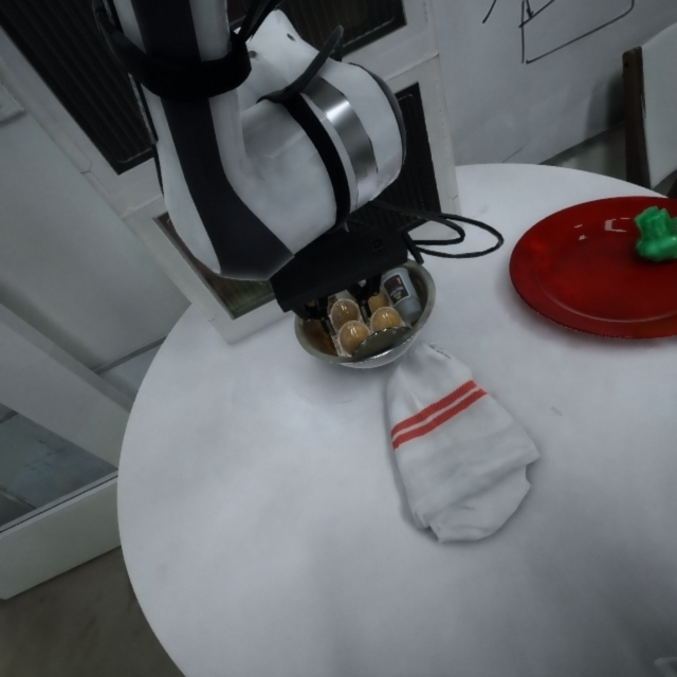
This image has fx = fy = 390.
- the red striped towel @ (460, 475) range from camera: 39.1 cm
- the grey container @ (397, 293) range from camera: 53.1 cm
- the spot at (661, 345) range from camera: 44.0 cm
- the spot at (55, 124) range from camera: 42.9 cm
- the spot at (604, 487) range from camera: 37.3 cm
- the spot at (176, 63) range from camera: 15.6 cm
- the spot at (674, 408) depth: 39.5 cm
